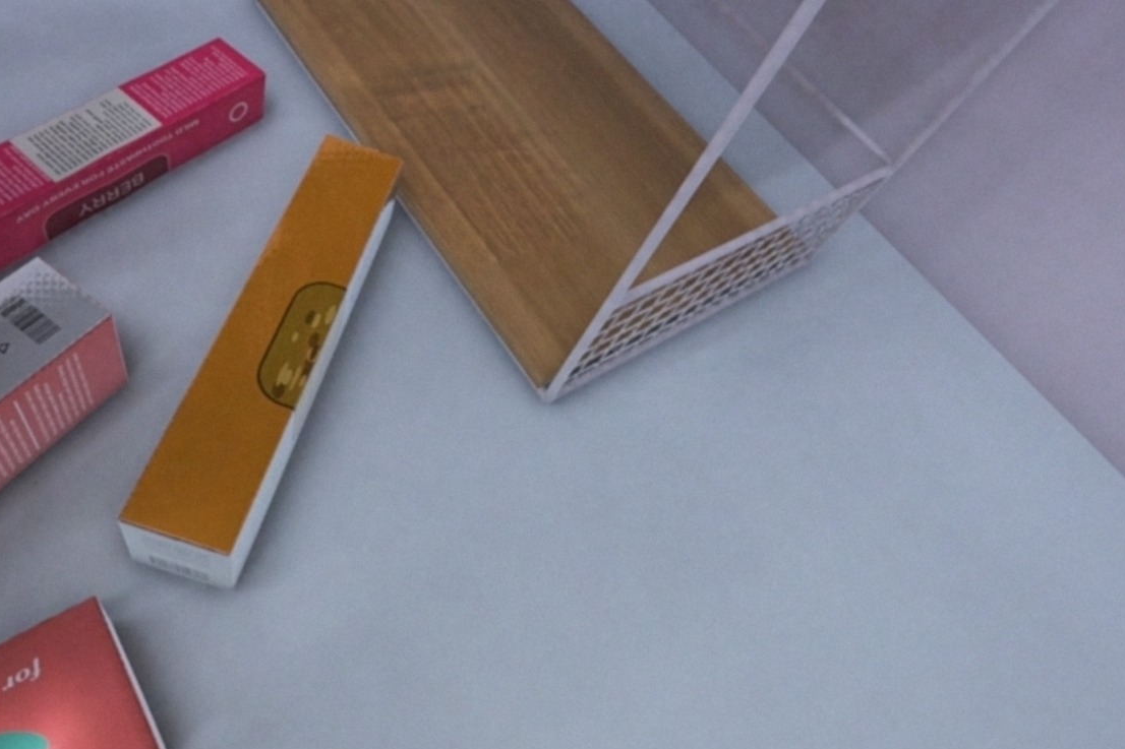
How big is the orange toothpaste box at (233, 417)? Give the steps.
Physical size ≈ 19.3 cm
Opposite edges: (168, 571), (351, 141)
Size in the image = √((351 - 168)² + (571 - 141)²) = 467 px
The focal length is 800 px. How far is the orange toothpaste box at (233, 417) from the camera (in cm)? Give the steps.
Distance = focal length × physical size / size in the image = 800 × 19.3 / 467 = 33.1 cm
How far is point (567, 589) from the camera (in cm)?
31.8
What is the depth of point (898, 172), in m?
0.469
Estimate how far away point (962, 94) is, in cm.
35.4
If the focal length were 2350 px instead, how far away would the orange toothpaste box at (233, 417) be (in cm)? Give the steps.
Distance = focal length × physical size / size in the image = 2350 × 19.3 / 467 = 97.1 cm
